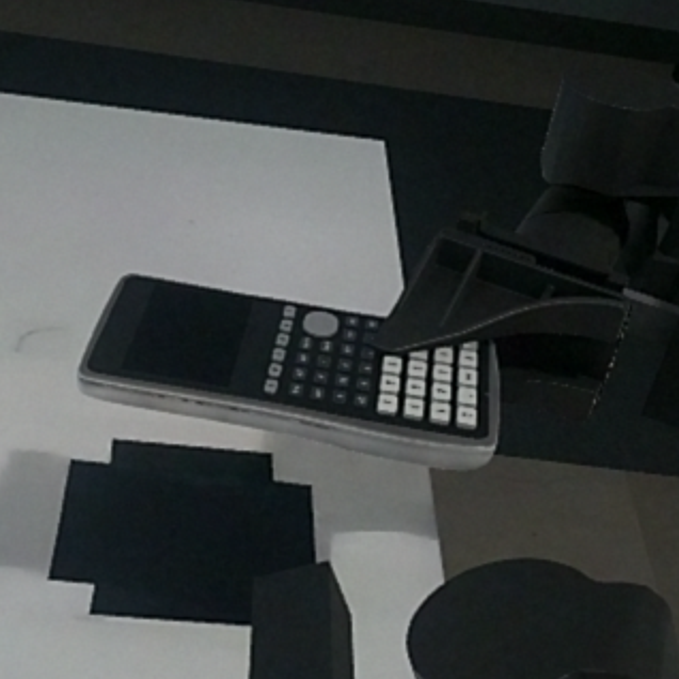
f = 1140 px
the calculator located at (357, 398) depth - 498 millimeters
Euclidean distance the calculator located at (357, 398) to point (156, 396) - 87 millimeters
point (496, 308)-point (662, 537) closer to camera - Point (496, 308)
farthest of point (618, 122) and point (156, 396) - Point (618, 122)
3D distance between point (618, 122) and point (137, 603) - 356 millimeters
